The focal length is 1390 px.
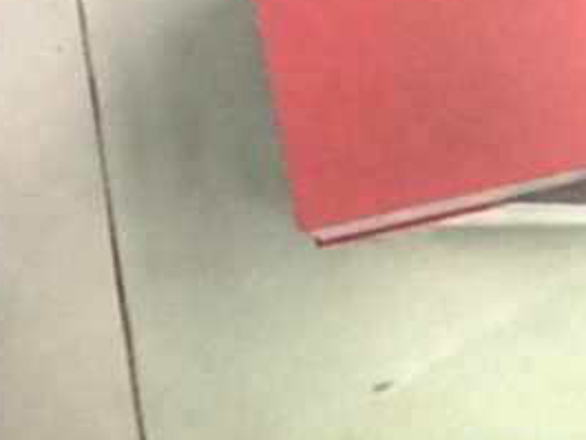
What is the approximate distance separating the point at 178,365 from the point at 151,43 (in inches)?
7.09

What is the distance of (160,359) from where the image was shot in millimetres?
737

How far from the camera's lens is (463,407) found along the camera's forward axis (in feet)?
2.27

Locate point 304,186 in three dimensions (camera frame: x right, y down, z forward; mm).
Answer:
(5, -15, 625)

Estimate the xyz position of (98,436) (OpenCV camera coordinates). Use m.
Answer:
(-0.104, 0.116, 0.737)

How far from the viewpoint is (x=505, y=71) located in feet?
2.01

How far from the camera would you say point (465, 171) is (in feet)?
1.99

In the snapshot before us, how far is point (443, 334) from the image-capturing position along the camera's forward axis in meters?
0.70

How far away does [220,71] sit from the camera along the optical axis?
2.492ft

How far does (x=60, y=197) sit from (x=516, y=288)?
25.5 centimetres

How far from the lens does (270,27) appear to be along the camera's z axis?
25.40 inches

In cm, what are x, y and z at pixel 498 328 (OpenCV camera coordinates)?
(10.3, 5.4, 69.4)

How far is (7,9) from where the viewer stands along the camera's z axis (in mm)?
801

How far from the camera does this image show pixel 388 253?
0.72m
